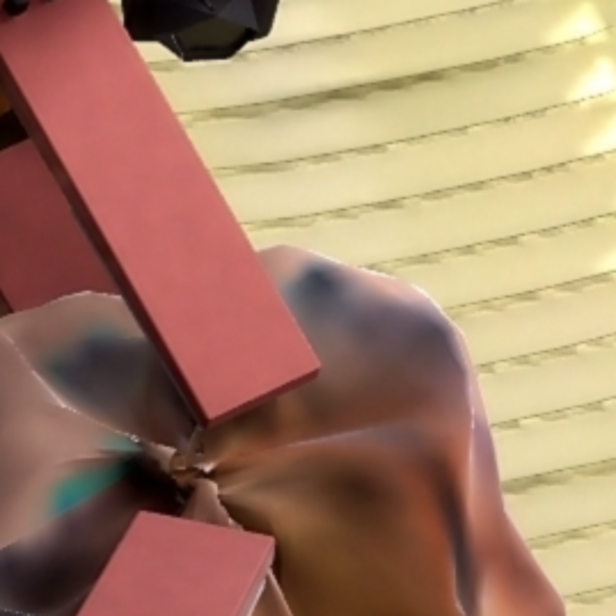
Question: Give an estimate of the distance between the point at (346, 5) and the point at (495, 177). Use meters.
Answer: About 0.066 m.

Question: From this vantage point, how far off is the point at (495, 177)? Use meters.
Answer: Around 0.941 m.

Question: What is the Euclidean distance between the point at (46, 344) and the point at (367, 543)? Use meters.
Answer: 0.068 m or so.

Question: In this photo, does the point at (46, 344) lie less than 1.2 m from the point the shot was taken from? Answer yes or no.
Answer: Yes.

Question: Depth check: which is nearer the camera, the point at (346, 5) or the point at (367, 543)?
Answer: The point at (367, 543) is closer to the camera.

